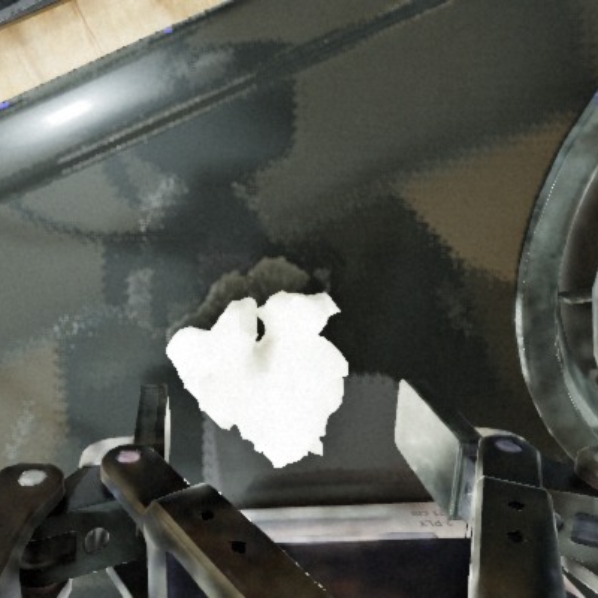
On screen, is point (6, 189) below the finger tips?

No.

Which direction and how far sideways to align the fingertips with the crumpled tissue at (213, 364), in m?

0.018 m to the left, more or less.

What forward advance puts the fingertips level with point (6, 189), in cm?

Roughly 3.8 cm ahead of the tips.

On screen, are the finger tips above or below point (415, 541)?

The finger tips appear above point (415, 541) in the photo.

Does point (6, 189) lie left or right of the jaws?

For point (6, 189), it's left.

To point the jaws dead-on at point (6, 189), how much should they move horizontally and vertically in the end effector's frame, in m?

Move the gripper 0.085 m to the left and 0.061 m up.

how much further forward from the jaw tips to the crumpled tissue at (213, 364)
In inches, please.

0.8 in forward.

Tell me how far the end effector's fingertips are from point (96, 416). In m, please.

roughly 0.082 m

